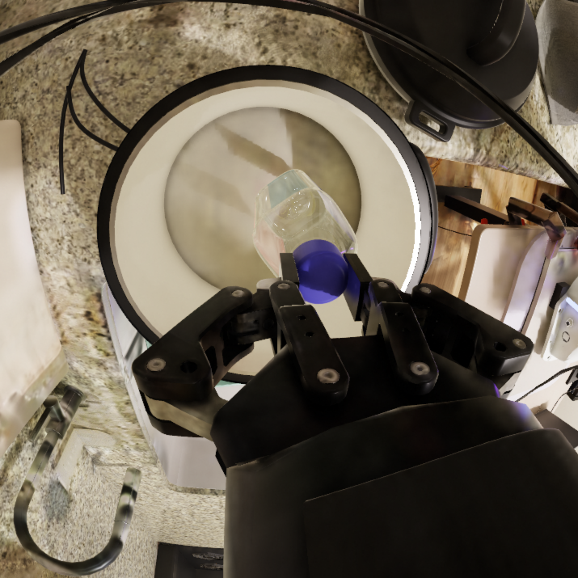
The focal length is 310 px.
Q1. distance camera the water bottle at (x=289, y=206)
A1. 188 mm

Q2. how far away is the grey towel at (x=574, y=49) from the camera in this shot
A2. 237 mm

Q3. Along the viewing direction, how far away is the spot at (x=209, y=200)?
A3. 319 mm

